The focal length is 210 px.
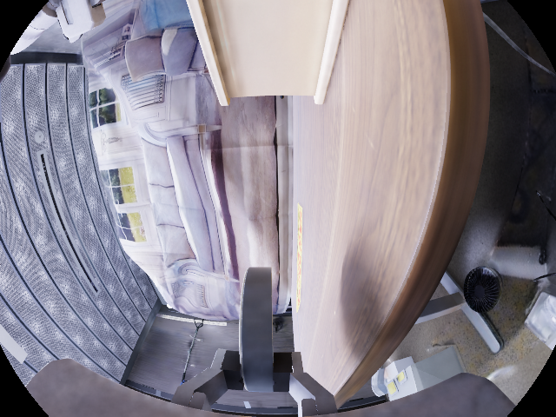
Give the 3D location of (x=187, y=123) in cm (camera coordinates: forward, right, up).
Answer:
(57.1, -27.5, 25.6)

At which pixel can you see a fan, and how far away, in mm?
(480, 294), 545 mm

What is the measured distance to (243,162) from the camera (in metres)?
0.64

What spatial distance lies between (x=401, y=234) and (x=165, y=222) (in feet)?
3.00

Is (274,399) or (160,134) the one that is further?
(274,399)

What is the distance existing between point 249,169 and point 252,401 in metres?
1.86

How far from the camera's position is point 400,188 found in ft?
0.26

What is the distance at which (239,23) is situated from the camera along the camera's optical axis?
0.12 m

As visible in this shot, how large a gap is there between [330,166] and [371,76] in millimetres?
112

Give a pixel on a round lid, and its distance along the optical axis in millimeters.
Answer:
(259, 369), 83 millimeters

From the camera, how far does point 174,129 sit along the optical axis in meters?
0.58

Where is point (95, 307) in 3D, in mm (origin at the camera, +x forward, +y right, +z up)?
(1145, -1485, -808)

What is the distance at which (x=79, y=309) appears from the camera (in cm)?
96.9

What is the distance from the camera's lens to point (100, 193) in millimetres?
1361

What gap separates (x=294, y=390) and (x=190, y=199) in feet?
2.48

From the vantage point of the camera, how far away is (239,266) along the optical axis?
82.6 centimetres

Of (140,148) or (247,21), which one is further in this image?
(140,148)

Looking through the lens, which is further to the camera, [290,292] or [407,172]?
[290,292]

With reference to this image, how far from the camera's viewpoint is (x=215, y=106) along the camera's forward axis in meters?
0.57
